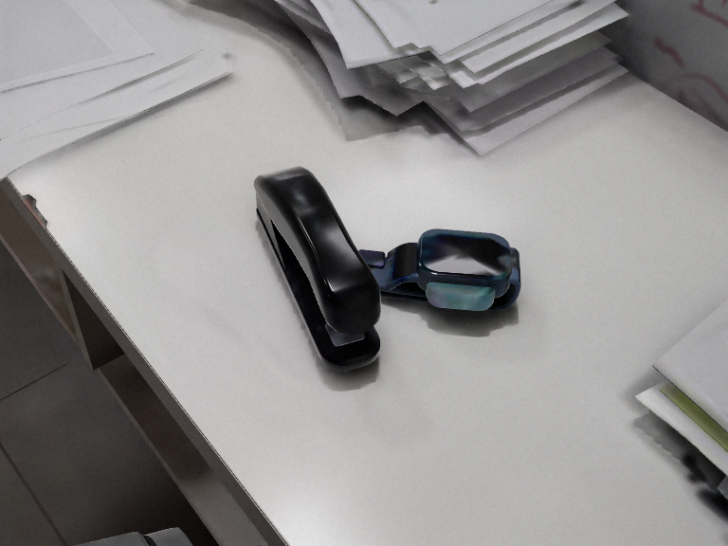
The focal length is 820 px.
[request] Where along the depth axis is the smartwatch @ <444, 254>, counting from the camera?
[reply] Estimated at 41.4 centimetres.
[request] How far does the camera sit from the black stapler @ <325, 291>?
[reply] I'd say 36.8 centimetres.
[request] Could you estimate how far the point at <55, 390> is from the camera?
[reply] Roughly 118.8 centimetres from the viewpoint.
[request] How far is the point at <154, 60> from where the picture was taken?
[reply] Roughly 54.9 centimetres.
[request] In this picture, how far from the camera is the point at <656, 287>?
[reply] Depth: 44.4 centimetres.
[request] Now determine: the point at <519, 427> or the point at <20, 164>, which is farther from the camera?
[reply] The point at <20, 164> is farther.
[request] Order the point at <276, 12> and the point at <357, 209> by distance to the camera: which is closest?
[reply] It's the point at <357, 209>.
